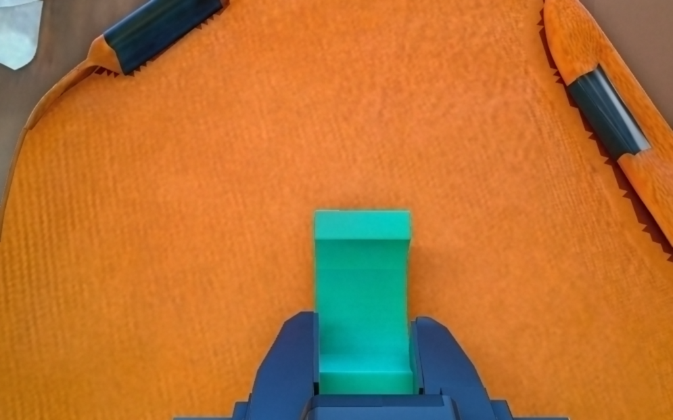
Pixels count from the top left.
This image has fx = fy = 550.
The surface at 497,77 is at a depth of 222 millimetres.
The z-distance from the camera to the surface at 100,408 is 198 millimetres.
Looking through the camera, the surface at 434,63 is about 224 millimetres away.
